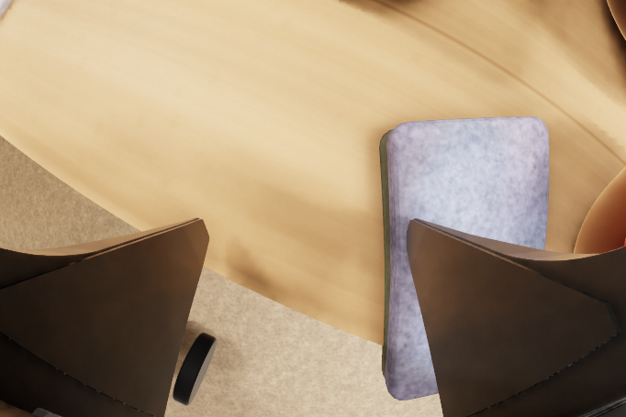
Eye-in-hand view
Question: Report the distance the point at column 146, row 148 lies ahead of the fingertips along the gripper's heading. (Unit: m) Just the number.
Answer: 0.034

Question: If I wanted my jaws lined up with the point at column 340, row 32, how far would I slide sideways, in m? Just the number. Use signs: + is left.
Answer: -0.015

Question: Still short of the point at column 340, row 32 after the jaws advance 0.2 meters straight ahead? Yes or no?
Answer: no

